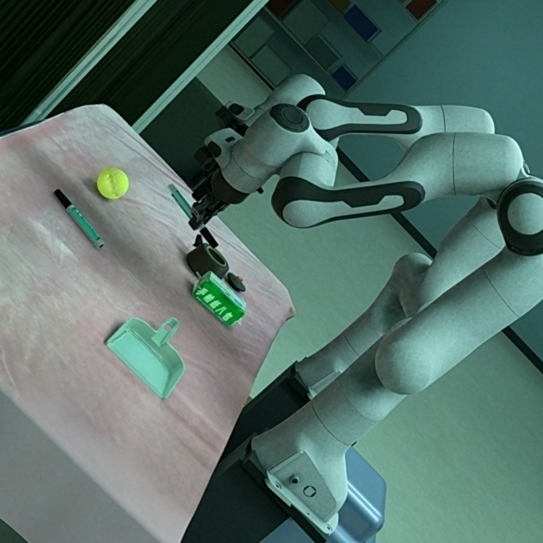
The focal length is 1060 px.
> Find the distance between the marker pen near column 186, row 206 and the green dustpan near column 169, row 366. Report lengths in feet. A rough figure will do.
1 ft
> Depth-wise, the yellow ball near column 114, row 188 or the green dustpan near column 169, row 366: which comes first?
the green dustpan
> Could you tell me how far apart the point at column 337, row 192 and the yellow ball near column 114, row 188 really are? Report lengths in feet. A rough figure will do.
2 ft
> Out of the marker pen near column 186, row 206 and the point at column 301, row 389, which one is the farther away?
the point at column 301, row 389
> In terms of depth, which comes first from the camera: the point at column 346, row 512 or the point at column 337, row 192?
the point at column 337, row 192
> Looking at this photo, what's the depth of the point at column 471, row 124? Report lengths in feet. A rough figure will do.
7 ft
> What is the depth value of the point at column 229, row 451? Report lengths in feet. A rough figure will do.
8 ft
